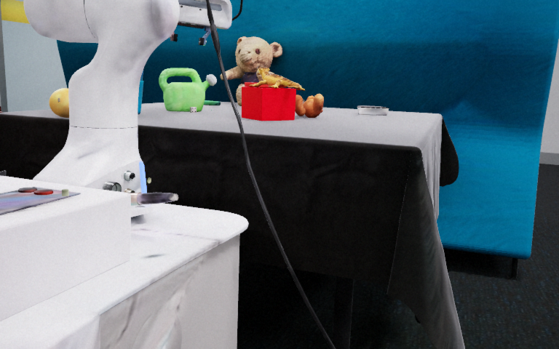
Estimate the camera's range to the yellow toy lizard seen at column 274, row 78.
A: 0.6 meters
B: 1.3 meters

B

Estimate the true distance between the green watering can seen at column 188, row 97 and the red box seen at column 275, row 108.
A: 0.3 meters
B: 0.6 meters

A

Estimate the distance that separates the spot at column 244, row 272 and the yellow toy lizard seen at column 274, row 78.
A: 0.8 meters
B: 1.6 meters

A

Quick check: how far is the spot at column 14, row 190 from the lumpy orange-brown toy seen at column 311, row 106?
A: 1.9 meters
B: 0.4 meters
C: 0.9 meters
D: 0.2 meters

C

